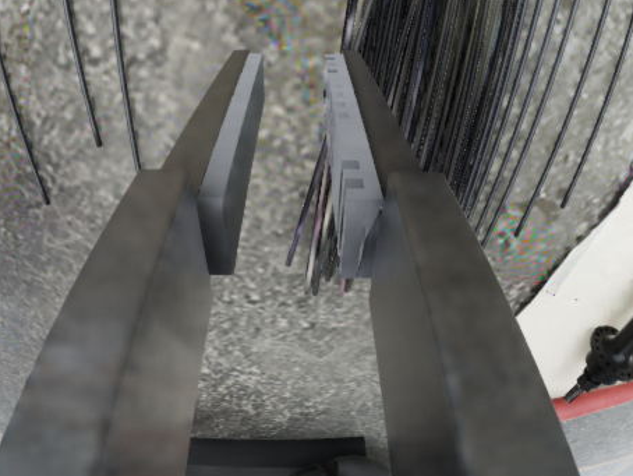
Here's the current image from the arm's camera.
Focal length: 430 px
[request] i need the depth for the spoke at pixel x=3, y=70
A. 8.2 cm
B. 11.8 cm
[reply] B.
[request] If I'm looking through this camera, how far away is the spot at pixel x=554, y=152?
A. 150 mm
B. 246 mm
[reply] A.
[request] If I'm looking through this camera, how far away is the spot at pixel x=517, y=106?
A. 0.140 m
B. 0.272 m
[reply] A.
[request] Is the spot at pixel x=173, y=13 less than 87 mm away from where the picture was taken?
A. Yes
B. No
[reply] B.
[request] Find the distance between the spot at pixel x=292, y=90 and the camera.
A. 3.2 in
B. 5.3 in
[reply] B.
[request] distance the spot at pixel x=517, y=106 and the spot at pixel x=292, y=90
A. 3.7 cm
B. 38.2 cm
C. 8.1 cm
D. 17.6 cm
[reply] C.
